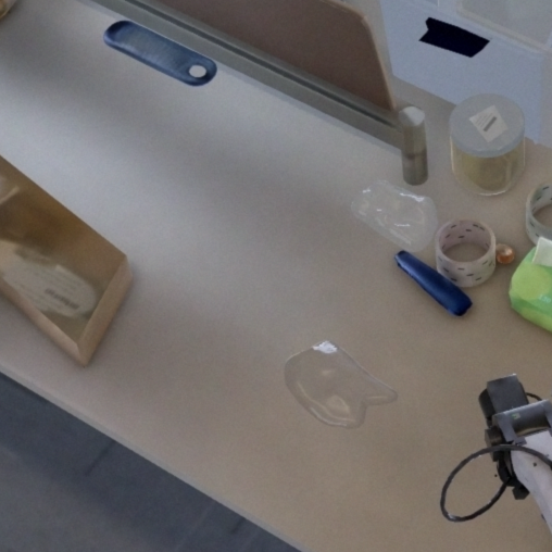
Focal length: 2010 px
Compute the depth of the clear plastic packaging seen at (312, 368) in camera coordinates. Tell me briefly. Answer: The clear plastic packaging seen at (312, 368) sits about 281 centimeters away.
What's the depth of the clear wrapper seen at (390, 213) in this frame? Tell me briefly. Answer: The clear wrapper seen at (390, 213) sits about 296 centimeters away.
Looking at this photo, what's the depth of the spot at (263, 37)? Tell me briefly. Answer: Looks like 299 centimeters.
